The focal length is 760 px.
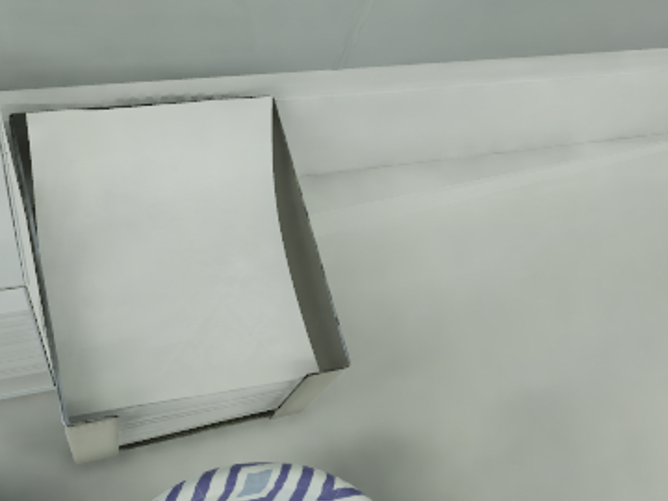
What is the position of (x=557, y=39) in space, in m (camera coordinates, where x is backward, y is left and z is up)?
(-0.506, -0.148, 0.139)

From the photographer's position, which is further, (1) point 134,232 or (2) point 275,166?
(2) point 275,166

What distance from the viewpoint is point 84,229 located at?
1.323ft

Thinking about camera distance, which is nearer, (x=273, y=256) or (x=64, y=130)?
(x=64, y=130)

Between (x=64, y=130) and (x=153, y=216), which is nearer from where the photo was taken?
(x=64, y=130)

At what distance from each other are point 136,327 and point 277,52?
172 millimetres

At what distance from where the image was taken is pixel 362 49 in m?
0.457

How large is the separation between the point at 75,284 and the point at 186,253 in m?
0.058

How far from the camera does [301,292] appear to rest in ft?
1.467

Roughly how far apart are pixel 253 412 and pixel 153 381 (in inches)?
3.97

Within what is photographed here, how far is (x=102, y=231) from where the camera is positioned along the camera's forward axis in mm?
406

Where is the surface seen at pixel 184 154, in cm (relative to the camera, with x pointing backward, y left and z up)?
(-41.7, 8.0, 5.1)

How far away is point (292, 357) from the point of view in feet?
1.312

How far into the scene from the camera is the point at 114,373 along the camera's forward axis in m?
0.379

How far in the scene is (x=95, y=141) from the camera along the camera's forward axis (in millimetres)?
397

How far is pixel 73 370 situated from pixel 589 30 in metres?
0.382

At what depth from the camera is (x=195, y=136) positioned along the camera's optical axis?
41.6 centimetres
